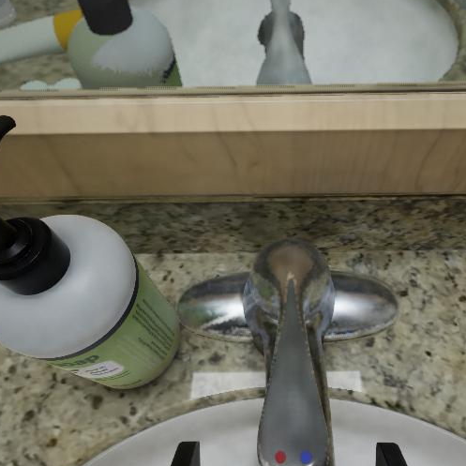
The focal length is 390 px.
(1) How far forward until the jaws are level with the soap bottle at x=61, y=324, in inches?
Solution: It's 0.9 inches.
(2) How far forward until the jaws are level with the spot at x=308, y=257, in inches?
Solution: It's 2.4 inches.
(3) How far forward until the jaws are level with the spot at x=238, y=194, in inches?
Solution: It's 4.3 inches.
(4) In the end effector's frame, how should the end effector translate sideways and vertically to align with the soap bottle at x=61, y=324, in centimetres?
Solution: Shift 9.0 centimetres left and 4.0 centimetres up.
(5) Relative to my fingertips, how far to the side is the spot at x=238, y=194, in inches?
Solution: Best guess: 1.0 inches left.
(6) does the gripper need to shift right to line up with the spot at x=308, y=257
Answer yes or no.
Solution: Yes.
